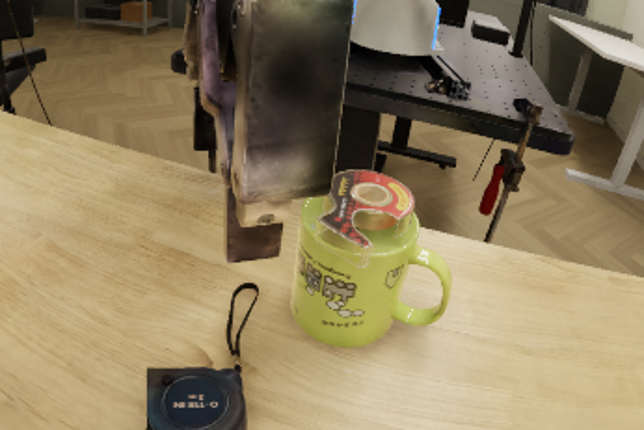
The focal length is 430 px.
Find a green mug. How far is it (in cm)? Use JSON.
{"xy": [334, 315], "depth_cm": 28.9}
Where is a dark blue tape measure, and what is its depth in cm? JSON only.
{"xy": [185, 406], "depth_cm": 21.3}
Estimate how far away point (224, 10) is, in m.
0.135
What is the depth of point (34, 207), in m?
0.394
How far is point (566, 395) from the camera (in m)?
0.269
